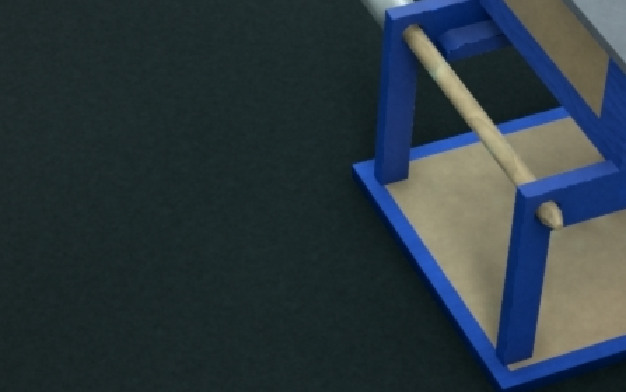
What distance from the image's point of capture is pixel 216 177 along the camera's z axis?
3.297ft

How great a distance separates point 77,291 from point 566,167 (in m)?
0.234

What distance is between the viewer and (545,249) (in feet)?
2.865

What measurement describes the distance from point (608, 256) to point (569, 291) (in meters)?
0.030

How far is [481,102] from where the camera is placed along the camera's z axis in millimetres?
1050

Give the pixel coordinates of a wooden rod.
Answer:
(462, 104)

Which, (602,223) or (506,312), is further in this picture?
(602,223)

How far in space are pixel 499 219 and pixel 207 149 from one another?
142 millimetres

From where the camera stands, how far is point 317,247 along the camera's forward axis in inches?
38.31

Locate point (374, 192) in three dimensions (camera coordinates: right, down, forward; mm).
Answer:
(28, -2, 990)

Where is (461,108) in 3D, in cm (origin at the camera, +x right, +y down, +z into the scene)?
(6.1, -3.6, 90.0)

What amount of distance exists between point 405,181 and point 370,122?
52mm

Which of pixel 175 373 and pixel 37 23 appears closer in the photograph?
pixel 175 373

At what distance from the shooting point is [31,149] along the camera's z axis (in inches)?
39.96

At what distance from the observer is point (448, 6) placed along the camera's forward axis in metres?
0.935

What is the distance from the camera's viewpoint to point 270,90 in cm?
105.1

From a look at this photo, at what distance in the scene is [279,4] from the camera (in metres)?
1.101

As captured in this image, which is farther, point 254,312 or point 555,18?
point 254,312
